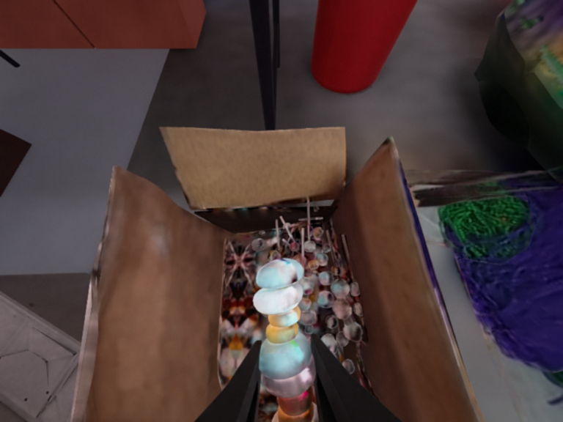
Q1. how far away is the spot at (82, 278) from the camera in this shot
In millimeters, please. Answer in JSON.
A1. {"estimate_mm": 453}

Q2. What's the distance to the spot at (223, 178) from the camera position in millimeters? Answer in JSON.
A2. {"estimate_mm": 281}

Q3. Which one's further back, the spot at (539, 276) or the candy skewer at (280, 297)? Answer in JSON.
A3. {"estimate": "spot at (539, 276)"}

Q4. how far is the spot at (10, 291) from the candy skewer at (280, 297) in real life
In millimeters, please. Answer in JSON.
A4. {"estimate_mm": 577}

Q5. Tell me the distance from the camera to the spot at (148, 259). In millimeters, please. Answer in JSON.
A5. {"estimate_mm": 193}

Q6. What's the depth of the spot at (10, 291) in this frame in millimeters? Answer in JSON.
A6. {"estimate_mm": 314}

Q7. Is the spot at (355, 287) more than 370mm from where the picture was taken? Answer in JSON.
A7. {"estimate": false}

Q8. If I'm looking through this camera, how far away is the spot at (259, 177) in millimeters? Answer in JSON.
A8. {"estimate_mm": 290}

